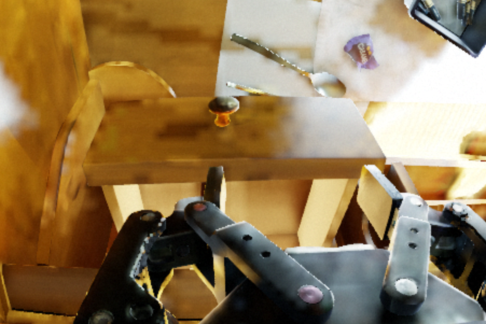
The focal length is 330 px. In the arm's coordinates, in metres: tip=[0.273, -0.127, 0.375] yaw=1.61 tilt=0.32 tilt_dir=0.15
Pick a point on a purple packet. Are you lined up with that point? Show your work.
Purple packet: pixel (362, 50)
Going straight down, the gripper lands at: (242, 7)
Gap right in the picture ≈ 0.189 m
Gap up in the picture ≈ -0.056 m
Picture right, in the arm's axes = (cos(yaw), sin(yaw)) = (cos(1.61), sin(1.61)) = (-0.039, 0.999)
Picture up, in the arm's axes = (-sin(yaw), cos(yaw)) = (-0.999, -0.039)
Move = gap right × picture right + gap up × picture up = 0.189 × (-0.039, 0.999) + (-0.056) × (-0.999, -0.039) = (0.049, 0.191) m
New position = tip + move = (0.273, -0.127) + (0.049, 0.191) = (0.322, 0.064) m
Distance to move = √(0.049² + 0.191²) = 0.197 m
Lined up (within 0.02 m)? 0.197 ≥ 0.02, so no
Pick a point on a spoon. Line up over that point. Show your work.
Spoon: pixel (324, 85)
Going straight down, the gripper lands at: (242, 7)
Gap right in the picture ≈ 0.139 m
Gap up in the picture ≈ -0.131 m
Picture right, in the arm's axes = (cos(yaw), sin(yaw)) = (cos(1.61), sin(1.61)) = (-0.039, 0.999)
Picture up, in the arm's axes = (-sin(yaw), cos(yaw)) = (-0.999, -0.039)
Move = gap right × picture right + gap up × picture up = 0.139 × (-0.039, 0.999) + (-0.131) × (-0.999, -0.039) = (0.125, 0.144) m
New position = tip + move = (0.273, -0.127) + (0.125, 0.144) = (0.398, 0.017) m
Distance to move = √(0.125² + 0.144²) = 0.191 m
Lined up to begin with (within 0.02 m)? 0.191 ≥ 0.02, so no
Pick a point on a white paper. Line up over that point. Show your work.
White paper: pixel (271, 26)
Going straight down, the gripper lands at: (242, 7)
Gap right in the picture ≈ 0.043 m
Gap up in the picture ≈ -0.031 m
Picture right, in the arm's axes = (cos(yaw), sin(yaw)) = (cos(1.61), sin(1.61)) = (-0.039, 0.999)
Picture up, in the arm's axes = (-sin(yaw), cos(yaw)) = (-0.999, -0.039)
Move = gap right × picture right + gap up × picture up = 0.043 × (-0.039, 0.999) + (-0.031) × (-0.999, -0.039) = (0.029, 0.044) m
New position = tip + move = (0.273, -0.127) + (0.029, 0.044) = (0.302, -0.083) m
Distance to move = √(0.029² + 0.044²) = 0.053 m
Lined up to begin with (within 0.02 m)? 0.053 ≥ 0.02, so no
